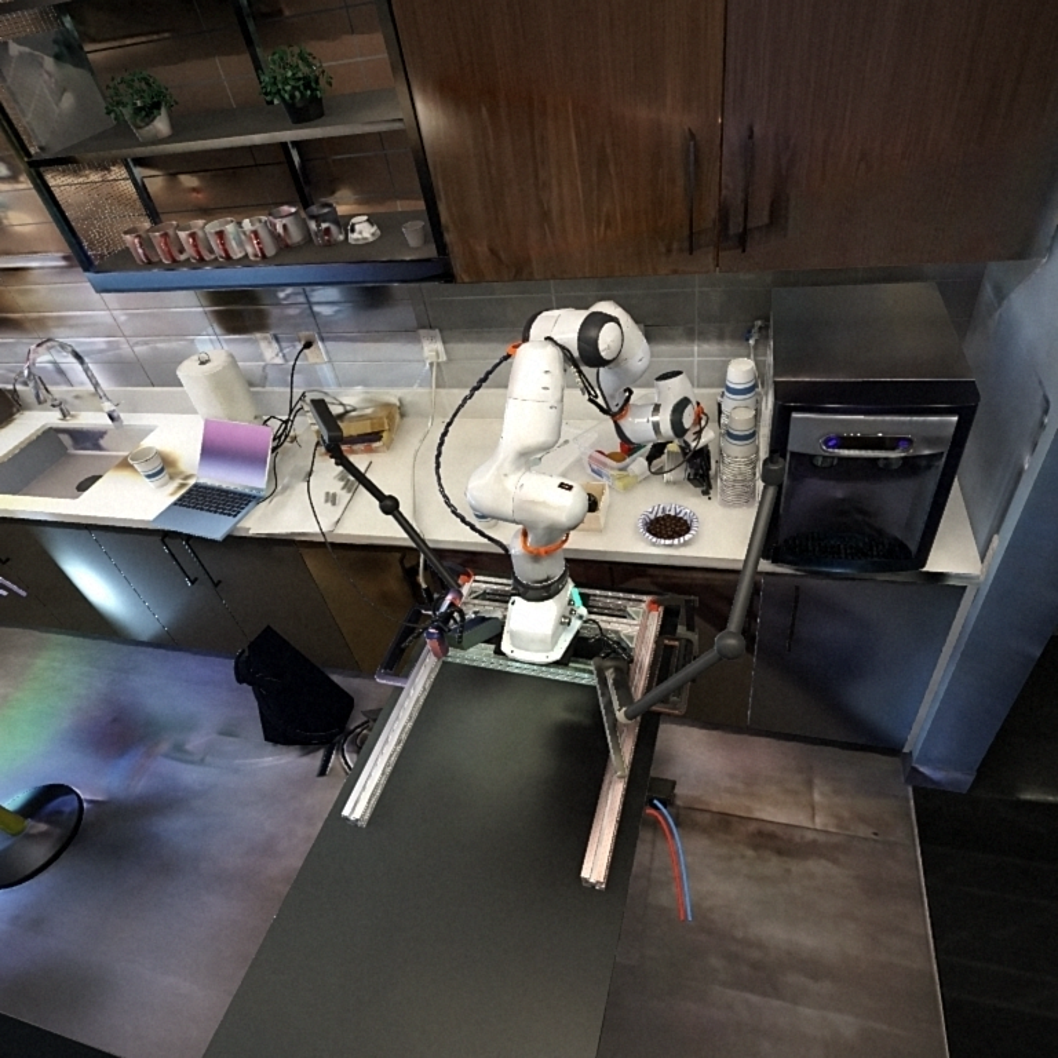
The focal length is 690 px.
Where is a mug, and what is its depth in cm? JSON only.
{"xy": [294, 223], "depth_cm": 179.5}
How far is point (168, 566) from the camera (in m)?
2.403
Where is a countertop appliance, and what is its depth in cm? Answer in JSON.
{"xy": [912, 398], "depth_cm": 130.3}
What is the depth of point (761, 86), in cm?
122.8
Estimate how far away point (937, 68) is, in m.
1.150
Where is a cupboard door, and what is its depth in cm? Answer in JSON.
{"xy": [863, 674], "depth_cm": 184.4}
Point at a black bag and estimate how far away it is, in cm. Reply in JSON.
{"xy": [299, 692], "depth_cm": 240.5}
